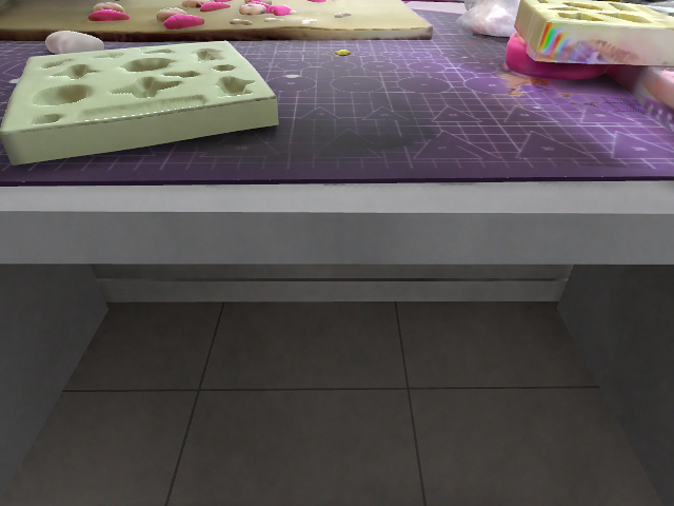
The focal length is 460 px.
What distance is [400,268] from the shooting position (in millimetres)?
1163

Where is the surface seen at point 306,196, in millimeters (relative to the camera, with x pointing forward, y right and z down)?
(173, -11, -21)

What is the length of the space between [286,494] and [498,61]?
778 millimetres

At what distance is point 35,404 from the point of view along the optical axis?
0.908 m

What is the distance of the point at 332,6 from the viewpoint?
420 mm

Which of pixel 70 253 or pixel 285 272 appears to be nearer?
pixel 70 253

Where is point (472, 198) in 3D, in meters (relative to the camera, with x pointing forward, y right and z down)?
(0.172, 0.051, -0.020)

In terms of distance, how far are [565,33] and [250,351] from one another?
37.92 inches

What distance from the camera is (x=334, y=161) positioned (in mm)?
192

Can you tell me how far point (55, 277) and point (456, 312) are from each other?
92.3 centimetres

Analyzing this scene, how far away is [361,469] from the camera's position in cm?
85.3

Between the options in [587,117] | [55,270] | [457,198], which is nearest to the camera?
[457,198]

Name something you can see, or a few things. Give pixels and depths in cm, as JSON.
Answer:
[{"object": "pale green silicone mold", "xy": [235, 97], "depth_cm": 20.9}, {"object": "pink dress doll", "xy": [183, 19], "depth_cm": 35.5}]

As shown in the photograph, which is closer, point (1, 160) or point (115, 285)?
point (1, 160)

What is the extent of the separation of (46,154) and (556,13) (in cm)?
26.4

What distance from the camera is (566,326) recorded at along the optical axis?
3.747ft

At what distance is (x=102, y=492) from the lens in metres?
0.825

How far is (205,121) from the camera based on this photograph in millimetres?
204
